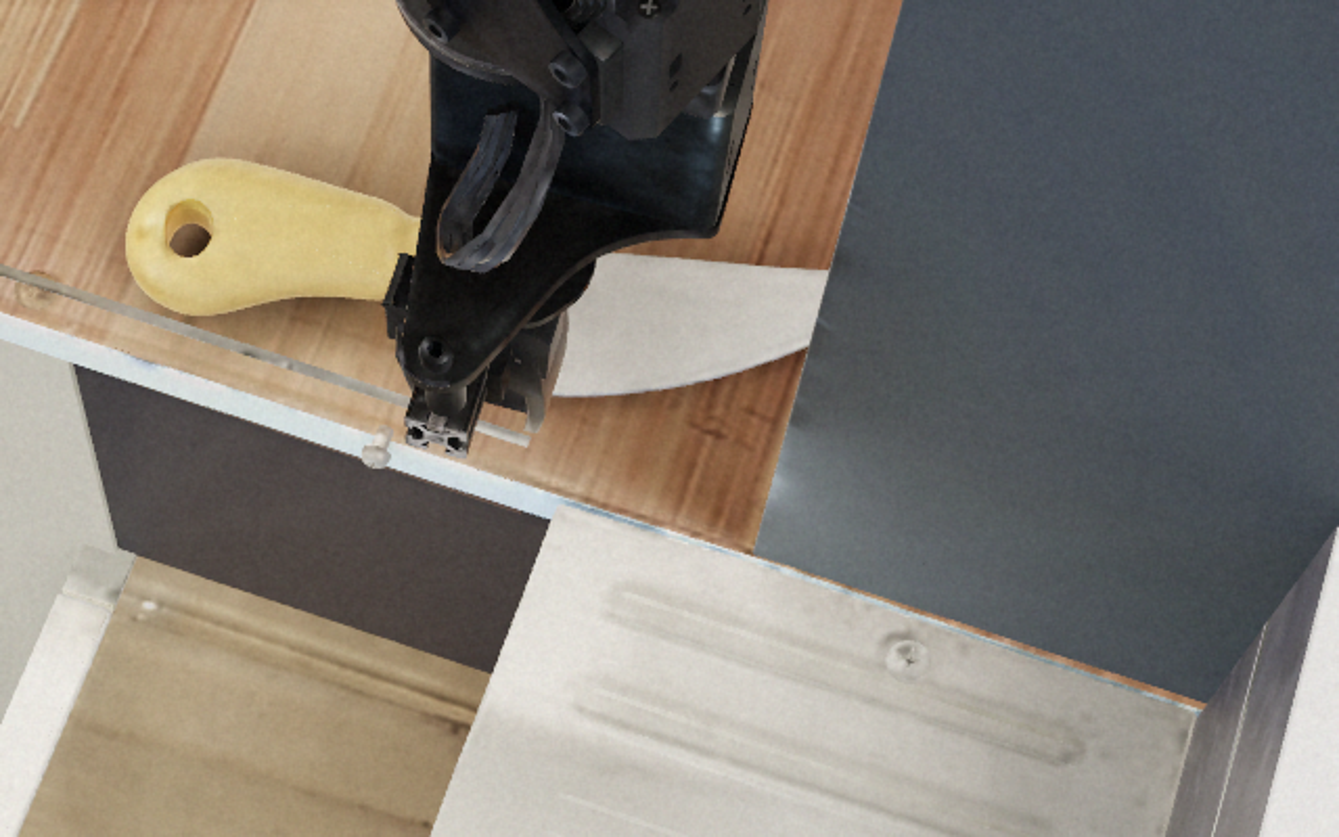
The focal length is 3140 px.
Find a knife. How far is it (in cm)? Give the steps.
Position in the image: (291, 250)
Edges: (273, 167), (273, 300)
Size in pixels = 300 − 167 = 133 px
Real size ≈ 2.4 cm
Distance = focal length × real size / size in pixels = 3140 × 2.4 / 133 = 56.7 cm
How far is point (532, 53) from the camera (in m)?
0.432
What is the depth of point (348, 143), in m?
0.590
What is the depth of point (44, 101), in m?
0.589
